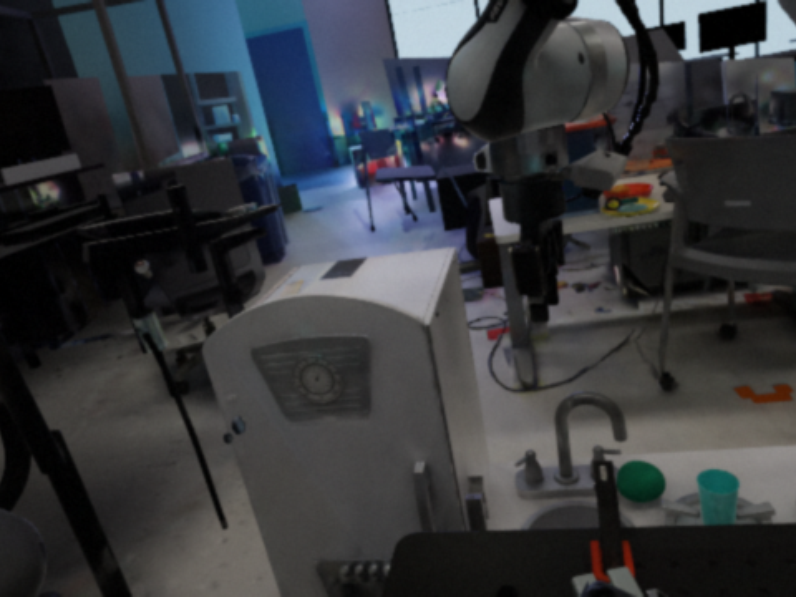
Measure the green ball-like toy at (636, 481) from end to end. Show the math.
Real span: about 6.6 cm
Endpoints: (617, 481), (666, 481)
Span in pixels = 666 - 617 = 49 px
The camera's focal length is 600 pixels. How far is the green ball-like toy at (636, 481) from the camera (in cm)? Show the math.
Depth = focal length * real span / span in pixels = 600 * 6.6 / 49 = 80.8 cm
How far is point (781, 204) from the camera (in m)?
1.55
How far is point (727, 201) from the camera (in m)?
1.65
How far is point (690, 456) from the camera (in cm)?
94.6
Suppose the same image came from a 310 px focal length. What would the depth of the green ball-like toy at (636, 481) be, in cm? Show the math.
Depth = focal length * real span / span in pixels = 310 * 6.6 / 49 = 41.8 cm
